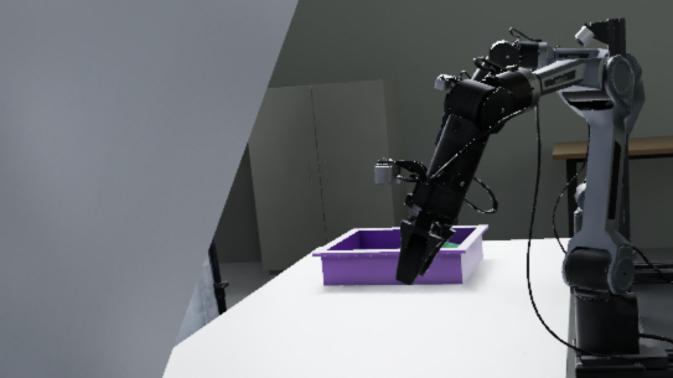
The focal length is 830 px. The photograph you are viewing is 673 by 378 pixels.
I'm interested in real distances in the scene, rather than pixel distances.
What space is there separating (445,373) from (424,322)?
27.6cm

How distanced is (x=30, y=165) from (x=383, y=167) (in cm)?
41.3

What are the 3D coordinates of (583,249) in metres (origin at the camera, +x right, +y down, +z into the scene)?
(0.378, 0.092, 1.237)

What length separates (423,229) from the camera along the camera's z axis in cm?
97.9

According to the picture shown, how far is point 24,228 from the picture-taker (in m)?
0.769

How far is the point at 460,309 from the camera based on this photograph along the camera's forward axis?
5.145 feet

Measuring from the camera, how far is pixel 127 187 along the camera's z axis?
2.402 ft

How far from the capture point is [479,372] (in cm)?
121.9

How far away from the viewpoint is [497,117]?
1.018 metres

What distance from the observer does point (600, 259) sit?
3.895 ft

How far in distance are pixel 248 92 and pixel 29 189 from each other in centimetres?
22.5

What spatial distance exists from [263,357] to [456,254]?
1.754 ft

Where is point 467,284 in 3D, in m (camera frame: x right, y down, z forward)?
(0.283, 0.205, 1.751)

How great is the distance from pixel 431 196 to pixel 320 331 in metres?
0.573

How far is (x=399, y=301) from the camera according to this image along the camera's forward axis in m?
1.667

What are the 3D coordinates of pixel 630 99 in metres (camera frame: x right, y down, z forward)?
(0.422, -0.129, 1.166)

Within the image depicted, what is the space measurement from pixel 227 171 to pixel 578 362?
0.729 m

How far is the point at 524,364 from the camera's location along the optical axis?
4.030ft
